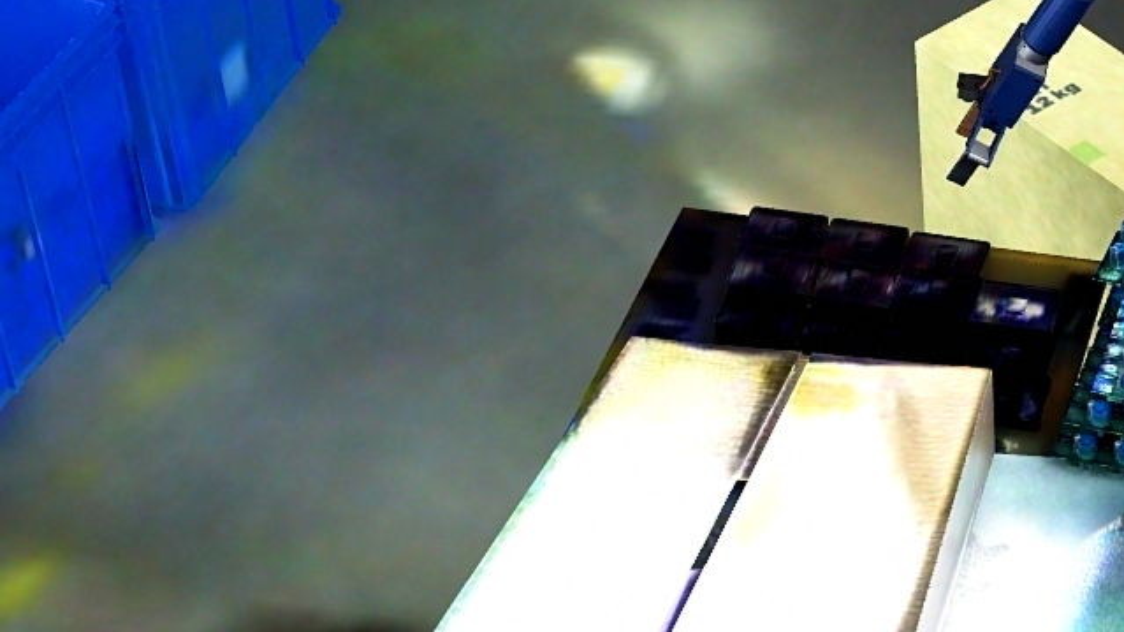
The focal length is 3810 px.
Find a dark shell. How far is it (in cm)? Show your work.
Location: (940, 249)
Edge pixels: (905, 251), (988, 263)
Span in pixels = √((988 - 905)² + (263 - 251)²) = 84 px
Physical span ≈ 9.9 cm
Depth = focal length · physical span / span in pixels = 3810 · 9.9 / 84 = 449.0 cm
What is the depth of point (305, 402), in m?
5.42
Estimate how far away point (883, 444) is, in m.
4.02
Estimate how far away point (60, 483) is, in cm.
533.8
